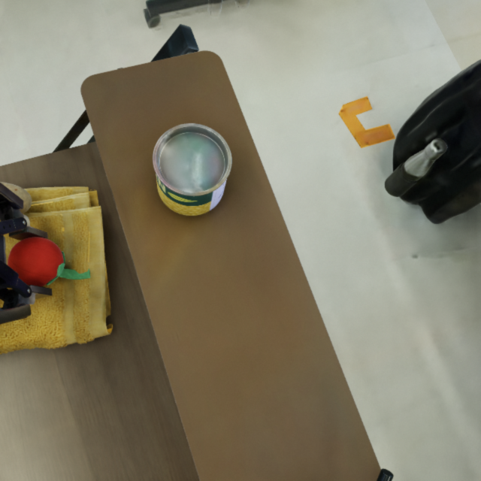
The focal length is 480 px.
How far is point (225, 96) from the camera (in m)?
0.483
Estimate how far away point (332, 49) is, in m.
1.513
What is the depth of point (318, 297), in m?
1.298
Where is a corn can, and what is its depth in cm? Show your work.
Position in the image: (201, 177)
Endpoints: (185, 124), (202, 214)
Apparent size = √((202 - 185)² + (214 - 124)²) = 92 px
Actual size ≈ 8.2 cm
Depth = focal length · actual size / apparent size = 480 · 8.2 / 92 = 42.8 cm
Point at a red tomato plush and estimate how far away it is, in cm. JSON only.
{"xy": [33, 270], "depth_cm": 47.3}
